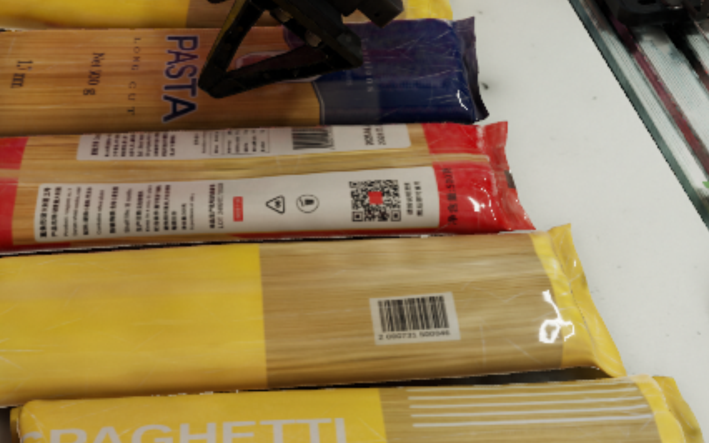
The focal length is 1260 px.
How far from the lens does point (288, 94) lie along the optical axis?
0.64m

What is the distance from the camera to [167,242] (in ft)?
1.91

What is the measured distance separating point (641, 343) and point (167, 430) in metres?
0.21

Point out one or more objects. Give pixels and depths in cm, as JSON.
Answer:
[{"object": "red pasta bag", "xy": [366, 164], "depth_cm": 60.4}, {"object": "yellow pasta bag", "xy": [180, 333], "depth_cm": 53.1}]

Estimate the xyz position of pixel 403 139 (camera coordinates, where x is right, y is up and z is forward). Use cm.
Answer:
(2.4, 4.1, 61.9)

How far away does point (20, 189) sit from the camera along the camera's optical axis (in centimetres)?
58.8

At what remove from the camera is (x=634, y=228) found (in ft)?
2.03

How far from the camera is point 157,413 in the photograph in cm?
50.6

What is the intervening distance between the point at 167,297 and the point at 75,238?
6.1 centimetres

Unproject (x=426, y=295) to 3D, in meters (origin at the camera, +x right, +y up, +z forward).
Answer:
(0.031, -0.032, 0.546)

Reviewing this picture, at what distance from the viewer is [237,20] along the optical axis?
0.57 meters

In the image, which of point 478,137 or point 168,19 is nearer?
point 478,137

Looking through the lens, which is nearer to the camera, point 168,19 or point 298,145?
point 298,145

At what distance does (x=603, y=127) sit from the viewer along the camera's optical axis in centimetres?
67.2

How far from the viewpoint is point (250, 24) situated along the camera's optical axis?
0.57 m

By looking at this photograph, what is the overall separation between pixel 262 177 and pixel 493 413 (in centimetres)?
16.6

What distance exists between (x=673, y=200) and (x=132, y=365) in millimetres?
284
